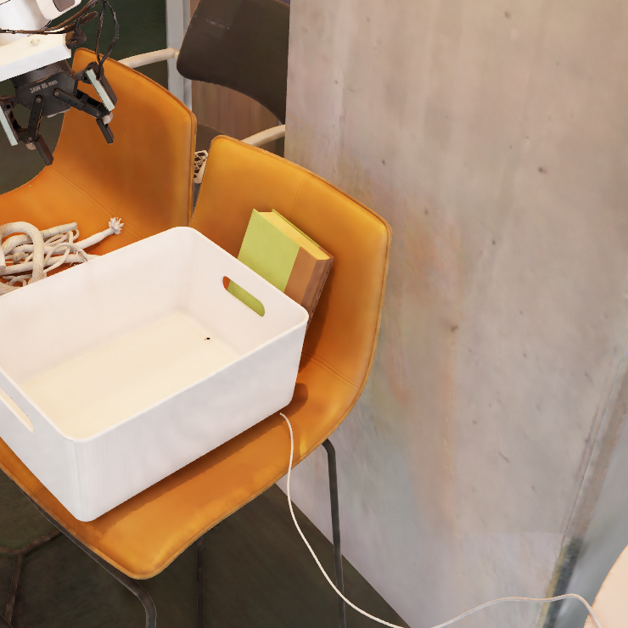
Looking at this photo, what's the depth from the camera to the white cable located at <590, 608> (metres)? Roughly 0.72 meters.
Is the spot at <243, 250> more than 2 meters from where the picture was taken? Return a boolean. false
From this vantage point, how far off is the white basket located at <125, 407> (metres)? I'd say 1.33 meters.
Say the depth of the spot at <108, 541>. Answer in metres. That's 1.16 meters.
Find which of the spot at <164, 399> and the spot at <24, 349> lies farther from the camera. The spot at <24, 349> is farther.
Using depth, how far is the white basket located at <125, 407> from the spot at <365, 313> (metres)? ~0.36 meters
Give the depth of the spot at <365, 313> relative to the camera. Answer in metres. About 1.32 meters.
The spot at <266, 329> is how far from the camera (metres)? About 1.36 meters from the camera.
